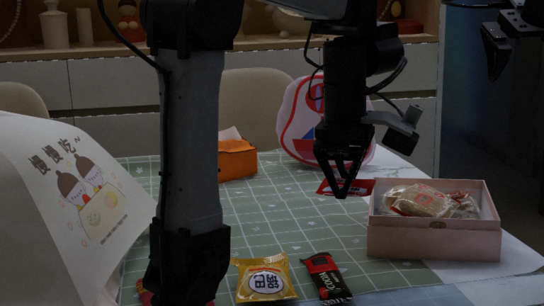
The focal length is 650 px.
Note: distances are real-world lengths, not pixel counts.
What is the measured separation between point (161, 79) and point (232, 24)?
0.311ft

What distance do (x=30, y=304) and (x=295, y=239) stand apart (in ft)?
1.432

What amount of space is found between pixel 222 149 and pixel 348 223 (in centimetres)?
34.8

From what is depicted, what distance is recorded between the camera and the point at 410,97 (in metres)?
2.310

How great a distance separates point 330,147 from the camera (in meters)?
0.846

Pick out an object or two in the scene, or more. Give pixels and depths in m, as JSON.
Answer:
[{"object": "chocolate bar", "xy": [320, 264], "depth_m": 0.950}, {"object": "yellow snack packet", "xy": [276, 284], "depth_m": 0.877}]

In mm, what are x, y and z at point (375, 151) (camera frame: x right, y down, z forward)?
(247, -3, 1547)

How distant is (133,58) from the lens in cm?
213.9

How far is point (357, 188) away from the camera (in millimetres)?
899

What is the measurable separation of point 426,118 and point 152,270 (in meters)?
1.753

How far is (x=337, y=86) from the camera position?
84.7 cm

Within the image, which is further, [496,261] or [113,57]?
[113,57]

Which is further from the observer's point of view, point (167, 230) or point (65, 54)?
point (65, 54)

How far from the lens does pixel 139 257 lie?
40.34 inches

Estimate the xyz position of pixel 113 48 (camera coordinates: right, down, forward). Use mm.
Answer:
(-527, -348, 2165)

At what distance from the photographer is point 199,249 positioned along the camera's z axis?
69.2 cm

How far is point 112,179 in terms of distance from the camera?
1.069 m

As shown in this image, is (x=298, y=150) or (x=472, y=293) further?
(x=298, y=150)
